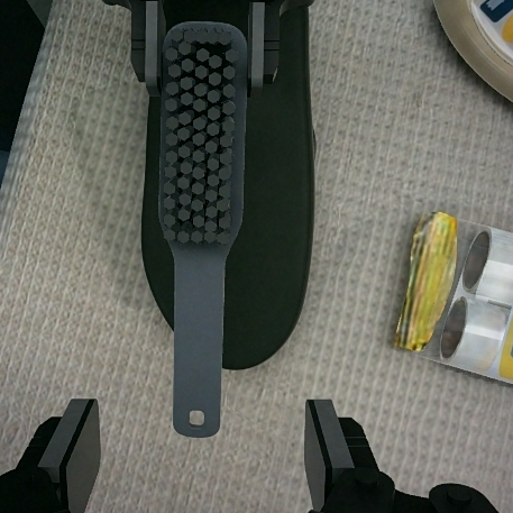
What would you say the width of the grey brush is, in cm?
3.6 cm.
Depth reading at the mayonnaise bottle at (509, 54), in cm?
46.5 cm.
How far away does the grey brush sit from the point where this was shot, in cm?
29.0 cm.
